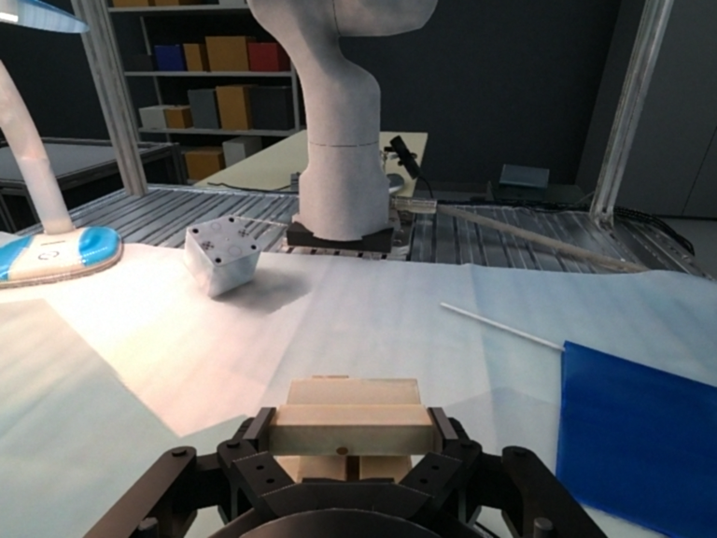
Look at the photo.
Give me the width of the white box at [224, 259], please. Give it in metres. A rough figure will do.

approx. 0.10 metres

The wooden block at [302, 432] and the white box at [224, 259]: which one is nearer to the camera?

the wooden block

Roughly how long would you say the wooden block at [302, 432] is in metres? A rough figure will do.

approx. 0.07 metres

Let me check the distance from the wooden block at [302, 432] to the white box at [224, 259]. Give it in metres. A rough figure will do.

approx. 0.36 metres

